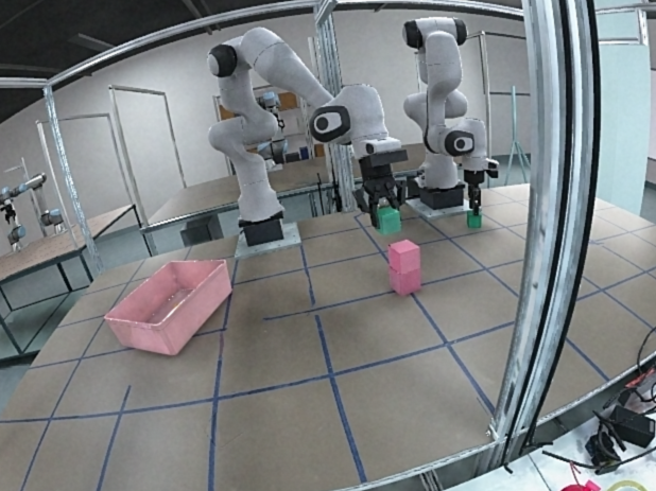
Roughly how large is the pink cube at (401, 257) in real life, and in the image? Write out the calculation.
Physical size ≈ 8.2 cm
Edges: (389, 261), (420, 252)
Size in pixels = √((420 − 389)² + (261 − 252)²) = 32 px
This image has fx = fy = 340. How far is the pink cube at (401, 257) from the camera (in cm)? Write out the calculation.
Distance = focal length × physical size ÷ size in pixels = 340 × 8.2 ÷ 32 = 87.1 cm
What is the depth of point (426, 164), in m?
1.30
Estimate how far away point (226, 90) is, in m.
0.91
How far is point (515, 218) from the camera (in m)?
1.21
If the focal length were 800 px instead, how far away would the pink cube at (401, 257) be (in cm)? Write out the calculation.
Distance = focal length × physical size ÷ size in pixels = 800 × 8.2 ÷ 32 = 205.0 cm
